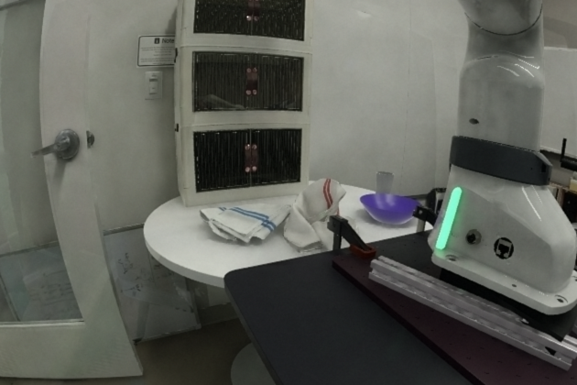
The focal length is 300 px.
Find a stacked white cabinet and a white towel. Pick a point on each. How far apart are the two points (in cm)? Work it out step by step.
Stacked white cabinet: at (242, 30), depth ≈ 82.6 cm
White towel: at (261, 214), depth ≈ 75.2 cm
Gap in the image plane ≈ 62.8 cm
Depth gap = 82.6 - 75.2 = 7.4 cm
Distance = sqrt(gap in the image plane^2 + depth gap^2) = sqrt(62.8^2 + 7.4^2) = 63.2 cm
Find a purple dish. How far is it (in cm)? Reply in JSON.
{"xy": [397, 204], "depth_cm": 96.7}
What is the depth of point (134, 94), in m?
0.998
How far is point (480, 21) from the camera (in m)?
0.238
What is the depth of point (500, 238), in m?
0.265
